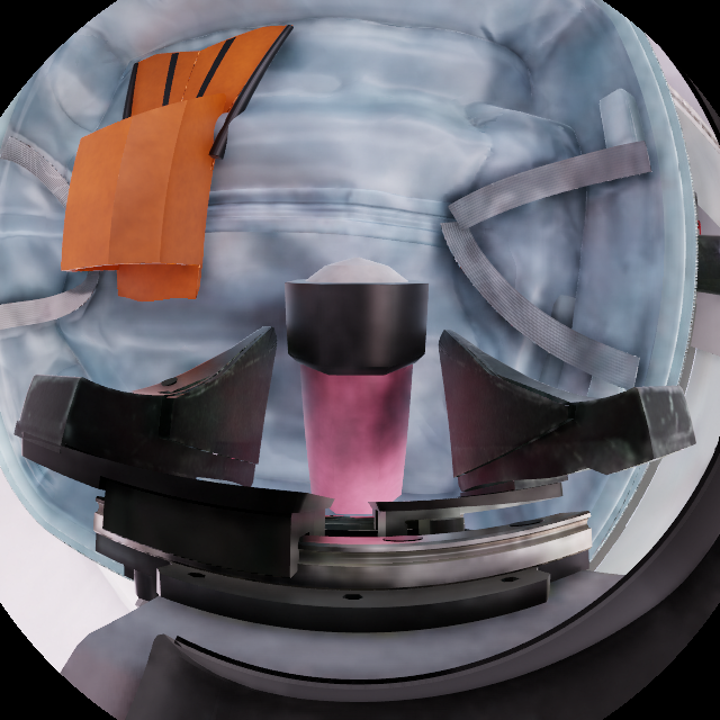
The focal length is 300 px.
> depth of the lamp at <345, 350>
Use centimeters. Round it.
12
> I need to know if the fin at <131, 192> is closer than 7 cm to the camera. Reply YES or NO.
NO
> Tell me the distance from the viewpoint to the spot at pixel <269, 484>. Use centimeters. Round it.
21
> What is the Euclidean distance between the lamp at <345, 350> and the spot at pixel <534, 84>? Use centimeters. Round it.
26
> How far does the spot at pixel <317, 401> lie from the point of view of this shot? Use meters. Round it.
0.14
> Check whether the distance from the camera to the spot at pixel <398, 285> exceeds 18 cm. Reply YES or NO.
NO
